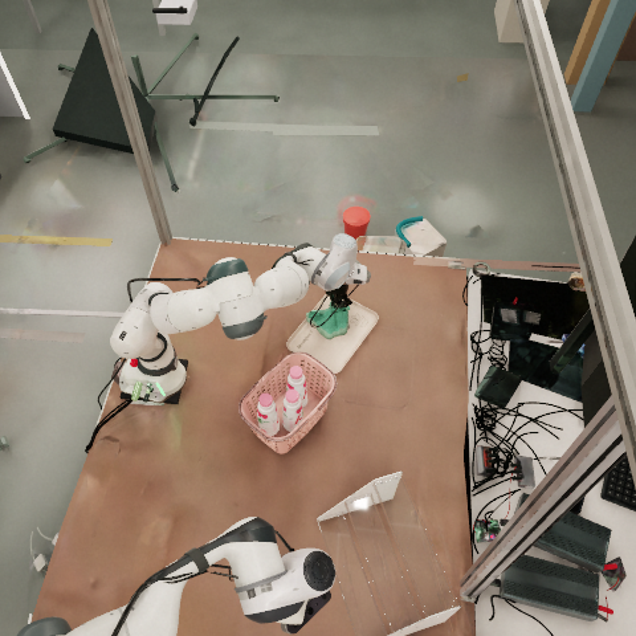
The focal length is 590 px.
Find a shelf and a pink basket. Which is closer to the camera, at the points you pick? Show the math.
Shelf: pixel (346, 573), depth ~ 164.3 cm
Pink basket: pixel (316, 399), depth ~ 195.9 cm
Compare the depths: 164.3 < 195.9
Answer: shelf
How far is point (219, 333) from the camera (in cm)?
214.1
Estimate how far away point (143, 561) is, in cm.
169.9
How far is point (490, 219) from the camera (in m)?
3.355
